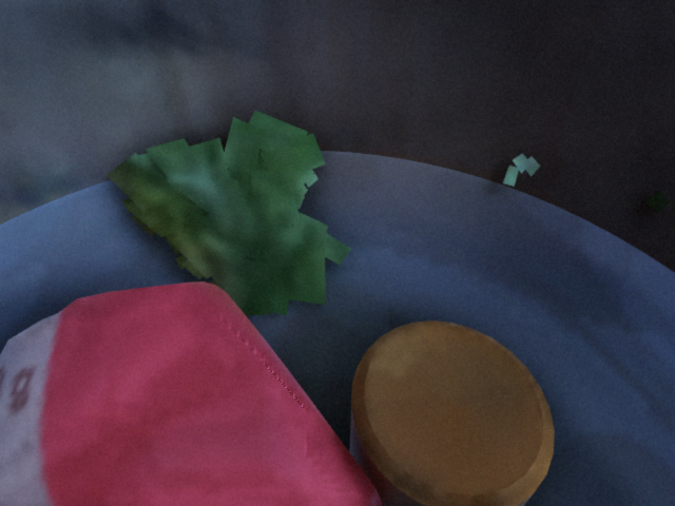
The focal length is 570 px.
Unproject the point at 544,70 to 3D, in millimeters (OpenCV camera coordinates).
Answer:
(48, -42, 134)

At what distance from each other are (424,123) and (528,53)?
1.12 inches

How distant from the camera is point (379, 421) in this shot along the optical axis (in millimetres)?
85

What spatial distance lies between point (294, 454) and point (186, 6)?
11.3 centimetres

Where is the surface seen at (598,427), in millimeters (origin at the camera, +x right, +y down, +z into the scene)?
(50, 33, 111)

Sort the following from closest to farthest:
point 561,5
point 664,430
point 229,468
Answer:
point 229,468, point 664,430, point 561,5

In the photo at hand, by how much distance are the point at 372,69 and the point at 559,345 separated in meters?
0.079

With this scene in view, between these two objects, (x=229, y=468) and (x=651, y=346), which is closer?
(x=229, y=468)

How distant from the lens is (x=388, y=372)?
90 mm

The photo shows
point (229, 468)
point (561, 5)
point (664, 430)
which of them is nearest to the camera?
point (229, 468)

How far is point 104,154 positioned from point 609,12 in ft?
0.397

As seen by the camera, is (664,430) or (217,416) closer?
(217,416)

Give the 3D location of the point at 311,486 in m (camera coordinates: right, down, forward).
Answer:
(-0.004, 0.032, 0.079)

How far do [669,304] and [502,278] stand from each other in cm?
3.3

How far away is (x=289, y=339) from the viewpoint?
12.4 cm

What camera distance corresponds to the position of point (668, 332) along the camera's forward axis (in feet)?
0.384

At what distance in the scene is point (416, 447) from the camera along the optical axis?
0.082 metres

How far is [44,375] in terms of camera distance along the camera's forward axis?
0.279 feet

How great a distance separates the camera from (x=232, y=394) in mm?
79

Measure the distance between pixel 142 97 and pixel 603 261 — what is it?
0.378ft

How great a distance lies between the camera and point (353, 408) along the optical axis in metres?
0.088

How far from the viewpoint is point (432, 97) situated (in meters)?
0.142

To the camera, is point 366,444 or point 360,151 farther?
point 360,151
